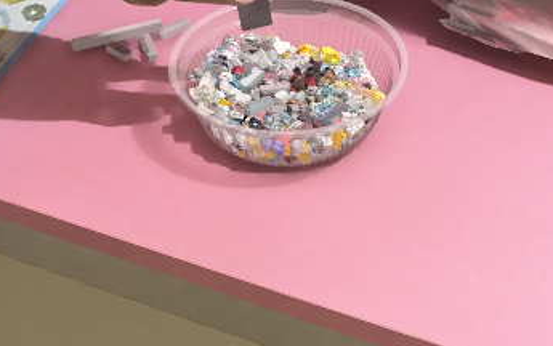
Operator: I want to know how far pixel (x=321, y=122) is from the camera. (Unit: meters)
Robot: 2.12
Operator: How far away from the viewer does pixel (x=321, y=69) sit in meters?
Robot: 2.19
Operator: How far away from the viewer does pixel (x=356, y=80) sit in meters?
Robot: 2.16
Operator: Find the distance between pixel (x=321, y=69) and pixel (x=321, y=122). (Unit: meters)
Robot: 0.08
